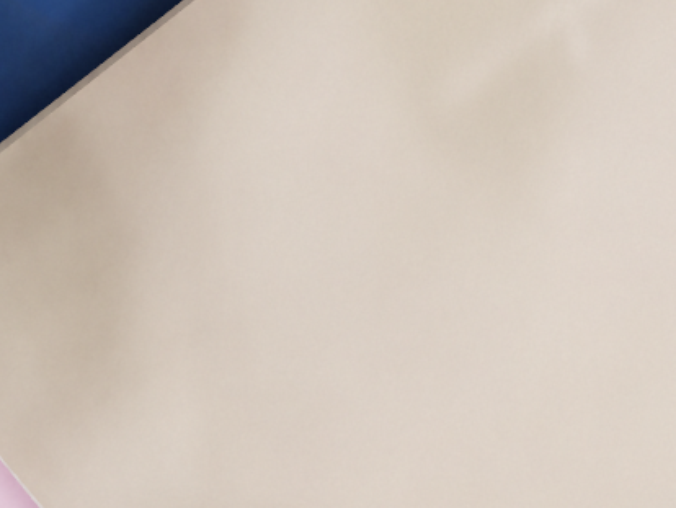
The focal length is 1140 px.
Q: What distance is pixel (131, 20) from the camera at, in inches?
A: 4.8 inches
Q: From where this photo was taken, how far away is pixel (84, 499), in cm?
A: 11.8 centimetres
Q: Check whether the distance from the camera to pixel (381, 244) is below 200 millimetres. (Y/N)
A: Y
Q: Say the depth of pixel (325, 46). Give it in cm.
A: 13.0 centimetres
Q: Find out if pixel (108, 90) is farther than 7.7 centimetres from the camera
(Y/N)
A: Y
